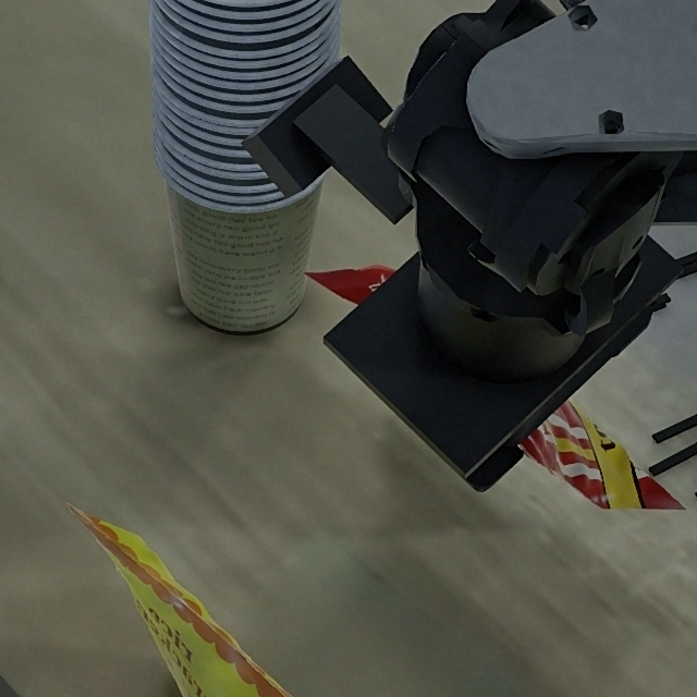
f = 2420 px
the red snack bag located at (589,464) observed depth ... 0.881m
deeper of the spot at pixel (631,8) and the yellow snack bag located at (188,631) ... the yellow snack bag located at (188,631)
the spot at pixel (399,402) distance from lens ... 0.774m
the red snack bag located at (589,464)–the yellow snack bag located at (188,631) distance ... 0.178m
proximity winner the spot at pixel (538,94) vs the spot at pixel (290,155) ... the spot at pixel (538,94)
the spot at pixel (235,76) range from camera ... 0.896m
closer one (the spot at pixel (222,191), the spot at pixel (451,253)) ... the spot at pixel (451,253)
